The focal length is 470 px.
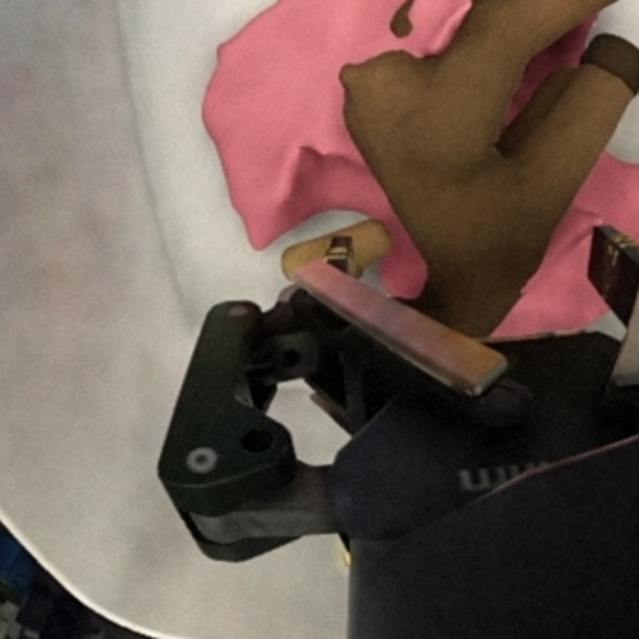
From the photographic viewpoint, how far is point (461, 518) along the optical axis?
1.79 inches

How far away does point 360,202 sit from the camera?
0.651 feet

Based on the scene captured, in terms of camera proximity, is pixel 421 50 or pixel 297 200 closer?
pixel 421 50

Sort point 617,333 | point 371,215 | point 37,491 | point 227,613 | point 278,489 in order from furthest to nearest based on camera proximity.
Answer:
1. point 617,333
2. point 371,215
3. point 227,613
4. point 37,491
5. point 278,489

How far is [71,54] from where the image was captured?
14.9 centimetres

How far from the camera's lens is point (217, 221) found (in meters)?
0.224

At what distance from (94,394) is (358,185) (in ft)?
0.459

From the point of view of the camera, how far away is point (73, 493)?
0.514ft

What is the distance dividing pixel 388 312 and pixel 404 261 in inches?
4.73

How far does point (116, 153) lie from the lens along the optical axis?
188 millimetres

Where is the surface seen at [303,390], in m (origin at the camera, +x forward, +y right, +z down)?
(0.269, -0.010, 0.041)

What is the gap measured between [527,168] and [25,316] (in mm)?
177

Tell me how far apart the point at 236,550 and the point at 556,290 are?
0.519 feet

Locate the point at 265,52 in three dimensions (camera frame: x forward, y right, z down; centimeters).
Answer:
(16.5, -2.4, -10.5)

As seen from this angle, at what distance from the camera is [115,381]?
19.0 cm

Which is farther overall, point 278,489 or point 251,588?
point 251,588

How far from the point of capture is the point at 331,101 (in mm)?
156
